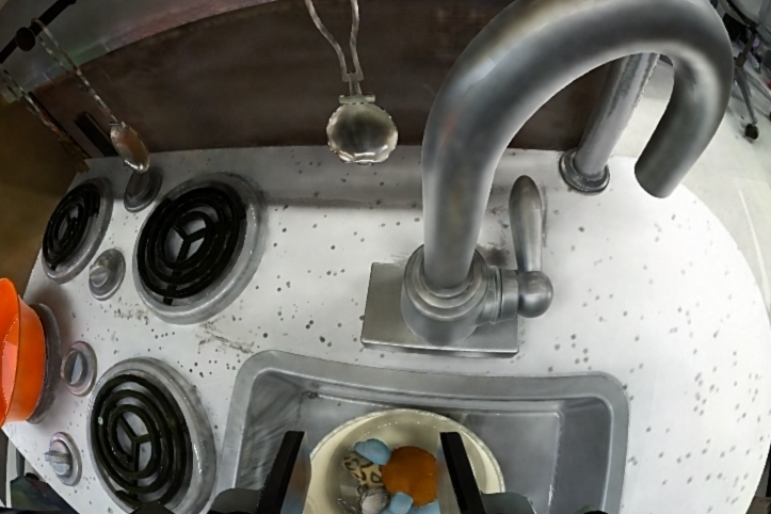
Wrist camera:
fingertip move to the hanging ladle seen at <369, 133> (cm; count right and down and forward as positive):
-0.4, -11.7, 10.1
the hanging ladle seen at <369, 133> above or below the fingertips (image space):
above
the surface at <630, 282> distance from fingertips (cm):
20.2
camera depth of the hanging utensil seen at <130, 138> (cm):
22.3
